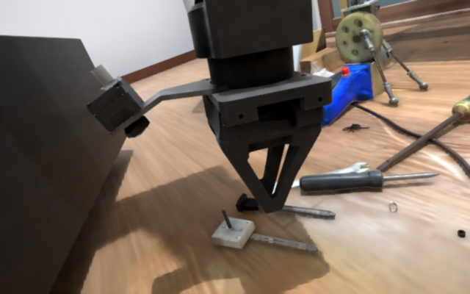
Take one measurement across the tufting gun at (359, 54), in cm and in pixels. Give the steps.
Real size: about 15.7 cm
Opposite edges: (346, 7), (372, 98)
Size in pixels = sqrt((372 - 346)^2 + (98 - 7)^2) = 95 px
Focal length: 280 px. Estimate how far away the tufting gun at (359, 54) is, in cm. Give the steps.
Depth = focal length * real size / size in pixels = 280 * 15.7 / 95 = 46.3 cm
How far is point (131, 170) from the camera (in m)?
0.53
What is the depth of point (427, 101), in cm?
41.1
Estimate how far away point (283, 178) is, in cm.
20.1
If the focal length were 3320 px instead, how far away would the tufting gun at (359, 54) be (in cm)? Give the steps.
Depth = focal length * real size / size in pixels = 3320 * 15.7 / 95 = 548.7 cm
